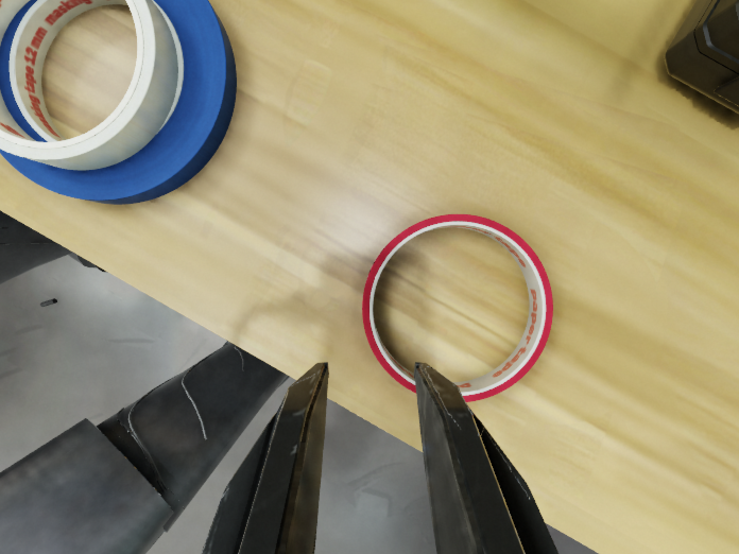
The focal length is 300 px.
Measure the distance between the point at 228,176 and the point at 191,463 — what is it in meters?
0.193

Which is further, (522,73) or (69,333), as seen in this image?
(69,333)

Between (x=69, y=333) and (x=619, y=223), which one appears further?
(x=69, y=333)

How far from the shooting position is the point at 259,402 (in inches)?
10.86

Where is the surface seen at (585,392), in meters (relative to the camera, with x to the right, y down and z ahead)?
(0.105, 0.056, 0.154)

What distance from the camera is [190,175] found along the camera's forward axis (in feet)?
0.468

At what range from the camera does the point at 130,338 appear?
75.9cm

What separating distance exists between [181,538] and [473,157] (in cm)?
110.8

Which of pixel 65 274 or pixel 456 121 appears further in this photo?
pixel 65 274

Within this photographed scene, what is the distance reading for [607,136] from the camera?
14.6cm

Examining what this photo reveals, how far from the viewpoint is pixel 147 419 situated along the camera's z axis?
20.7 centimetres

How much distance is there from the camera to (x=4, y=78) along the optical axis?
13.1 cm

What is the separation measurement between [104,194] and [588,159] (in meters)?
0.227

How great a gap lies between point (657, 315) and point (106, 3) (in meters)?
0.306

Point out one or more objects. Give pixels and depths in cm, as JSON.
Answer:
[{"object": "red tape roll", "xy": [536, 277], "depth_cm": 13.9}]

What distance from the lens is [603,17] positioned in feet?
0.467

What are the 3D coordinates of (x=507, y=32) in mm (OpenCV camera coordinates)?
(65, -117, 142)

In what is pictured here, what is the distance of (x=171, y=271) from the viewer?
0.490ft
